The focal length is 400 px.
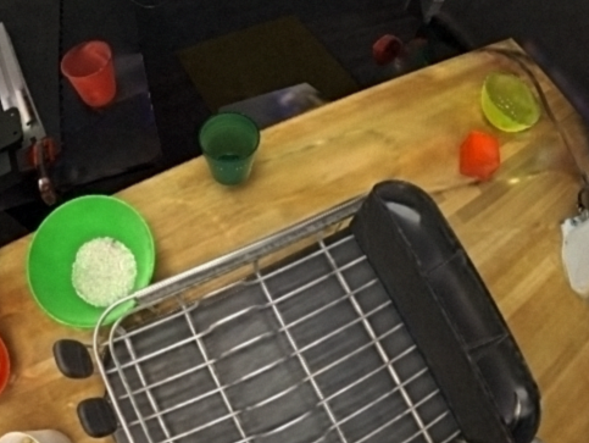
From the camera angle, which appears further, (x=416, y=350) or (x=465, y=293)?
(x=416, y=350)

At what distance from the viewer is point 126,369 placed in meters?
0.401

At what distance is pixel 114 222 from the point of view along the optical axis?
1.501ft

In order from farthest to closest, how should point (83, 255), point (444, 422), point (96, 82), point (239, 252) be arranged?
point (96, 82), point (83, 255), point (444, 422), point (239, 252)

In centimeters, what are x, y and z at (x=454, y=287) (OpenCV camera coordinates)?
(17.2, 7.2, 40.1)

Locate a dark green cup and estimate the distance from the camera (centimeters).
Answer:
(227,142), 52.9 centimeters

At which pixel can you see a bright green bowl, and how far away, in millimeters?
(72,220), 437 millimeters

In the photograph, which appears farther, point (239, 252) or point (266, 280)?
point (266, 280)

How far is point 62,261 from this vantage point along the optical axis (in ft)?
1.437

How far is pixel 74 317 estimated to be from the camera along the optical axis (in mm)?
393

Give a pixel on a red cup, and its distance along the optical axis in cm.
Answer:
(78, 68), 51.5 cm

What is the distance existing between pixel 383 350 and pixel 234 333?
0.168 metres

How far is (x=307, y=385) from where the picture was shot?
41.8cm

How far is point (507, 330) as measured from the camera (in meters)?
0.340

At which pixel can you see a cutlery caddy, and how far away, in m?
[454, 333], 0.340 m

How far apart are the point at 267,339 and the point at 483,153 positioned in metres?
0.412

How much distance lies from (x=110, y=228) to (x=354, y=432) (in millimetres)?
382

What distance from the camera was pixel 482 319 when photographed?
0.373 m

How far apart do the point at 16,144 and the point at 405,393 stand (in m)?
0.590

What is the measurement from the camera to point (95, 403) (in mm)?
304

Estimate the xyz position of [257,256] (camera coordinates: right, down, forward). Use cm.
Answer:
(-3.8, 3.7, 41.7)
